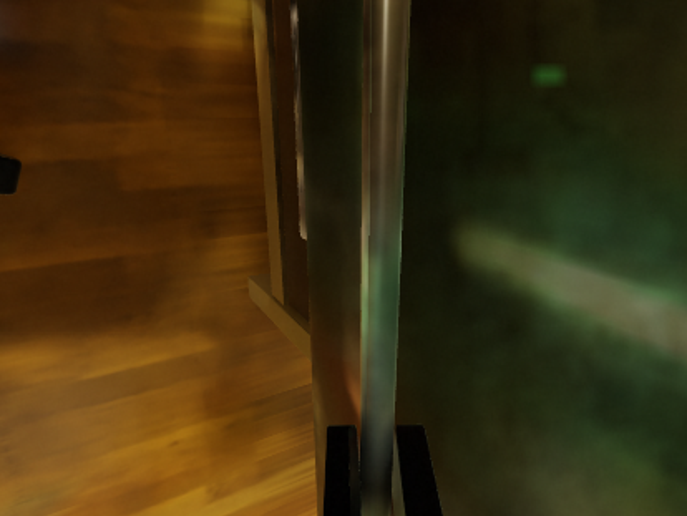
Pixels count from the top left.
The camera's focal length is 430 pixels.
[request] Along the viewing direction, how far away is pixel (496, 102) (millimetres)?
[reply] 94 mm.
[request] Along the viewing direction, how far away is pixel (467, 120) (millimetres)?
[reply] 102 mm.
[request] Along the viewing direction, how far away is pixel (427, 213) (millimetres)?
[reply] 120 mm.
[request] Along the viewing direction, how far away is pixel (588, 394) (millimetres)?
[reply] 84 mm.
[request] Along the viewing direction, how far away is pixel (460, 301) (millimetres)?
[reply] 113 mm.
